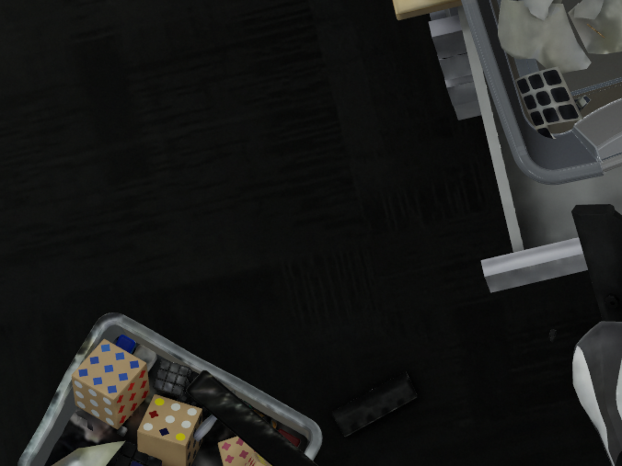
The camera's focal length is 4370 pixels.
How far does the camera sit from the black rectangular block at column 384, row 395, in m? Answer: It's roughly 5.60 metres from the lens.
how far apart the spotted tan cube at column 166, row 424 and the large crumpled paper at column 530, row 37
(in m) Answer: I'd say 0.97 metres.
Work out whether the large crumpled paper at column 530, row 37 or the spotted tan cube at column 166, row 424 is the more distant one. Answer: The spotted tan cube, I'd say.
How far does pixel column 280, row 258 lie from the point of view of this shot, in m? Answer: Close to 5.65 metres.
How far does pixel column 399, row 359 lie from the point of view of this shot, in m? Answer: That's 5.62 metres.
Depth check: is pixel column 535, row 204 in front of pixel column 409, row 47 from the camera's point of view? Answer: Yes.
